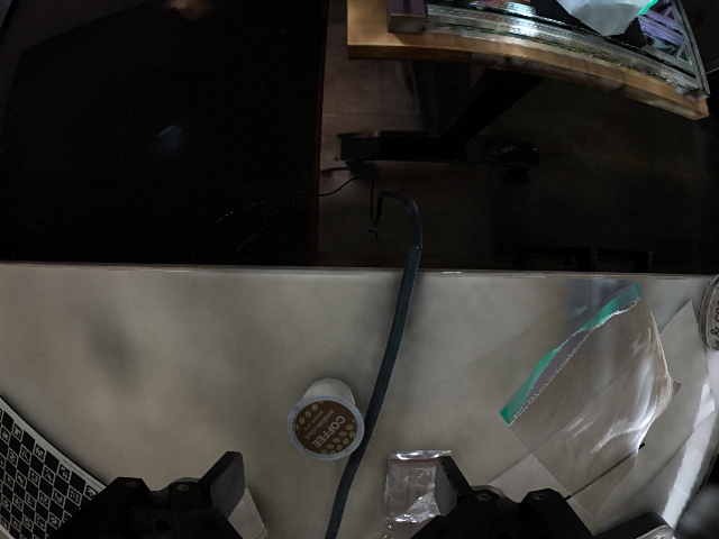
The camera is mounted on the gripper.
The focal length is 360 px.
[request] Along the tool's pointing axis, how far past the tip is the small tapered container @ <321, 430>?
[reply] 5.7 cm
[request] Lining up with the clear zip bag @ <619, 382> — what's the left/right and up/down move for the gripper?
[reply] 19.5 cm to the right / 1.8 cm up
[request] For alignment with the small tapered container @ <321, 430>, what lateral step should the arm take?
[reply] 1.4 cm to the left
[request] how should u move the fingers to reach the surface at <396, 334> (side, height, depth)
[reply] 3.3 cm to the right / 6.0 cm up / 7.1 cm forward
